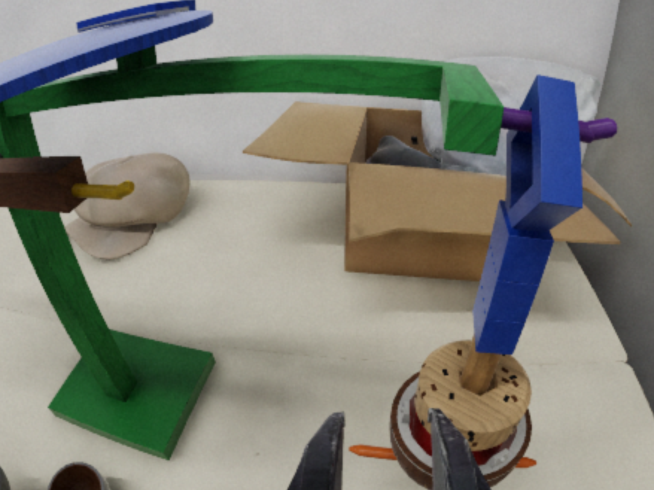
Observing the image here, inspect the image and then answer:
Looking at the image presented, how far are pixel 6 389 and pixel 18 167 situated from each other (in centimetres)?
36.8

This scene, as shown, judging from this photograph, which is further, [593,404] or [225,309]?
[225,309]

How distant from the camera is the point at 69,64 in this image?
0.258 ft

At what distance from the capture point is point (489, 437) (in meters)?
0.140

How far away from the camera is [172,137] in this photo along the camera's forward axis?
0.762 meters

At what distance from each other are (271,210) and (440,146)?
28.6 centimetres

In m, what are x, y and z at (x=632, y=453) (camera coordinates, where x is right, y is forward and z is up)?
(0.284, 0.273, -0.198)

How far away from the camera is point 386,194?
388 mm

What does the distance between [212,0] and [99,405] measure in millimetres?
628

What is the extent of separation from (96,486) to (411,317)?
37.0cm

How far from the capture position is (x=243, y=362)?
40.6cm

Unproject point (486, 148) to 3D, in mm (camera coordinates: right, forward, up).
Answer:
(41, 98, 25)

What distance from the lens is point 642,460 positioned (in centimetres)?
26.3

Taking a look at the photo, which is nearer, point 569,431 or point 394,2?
point 569,431

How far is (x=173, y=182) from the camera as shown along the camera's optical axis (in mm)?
621

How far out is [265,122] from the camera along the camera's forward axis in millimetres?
718

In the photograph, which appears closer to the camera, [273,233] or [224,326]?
[224,326]

